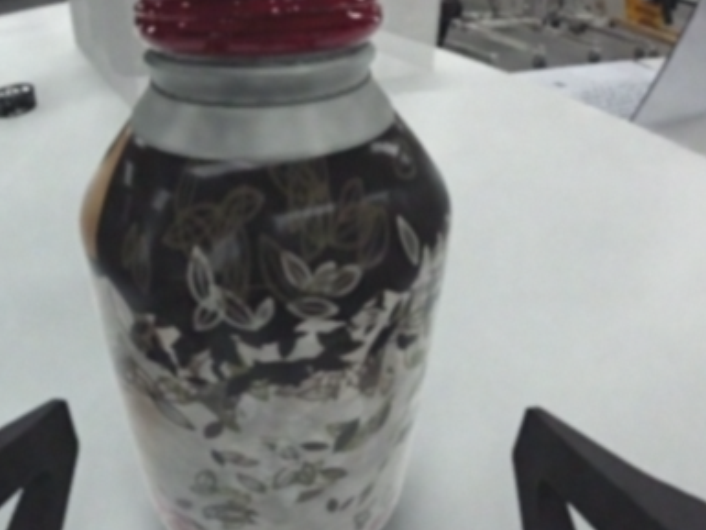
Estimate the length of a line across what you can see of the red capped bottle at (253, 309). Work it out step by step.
Physical span ≈ 5.5 cm
Edges: (97, 315), (439, 304)
Span in the image = √((439 - 97)² + (315 - 304)²) = 342 px
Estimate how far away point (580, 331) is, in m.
0.196
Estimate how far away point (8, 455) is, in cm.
8.3
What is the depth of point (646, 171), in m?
0.314
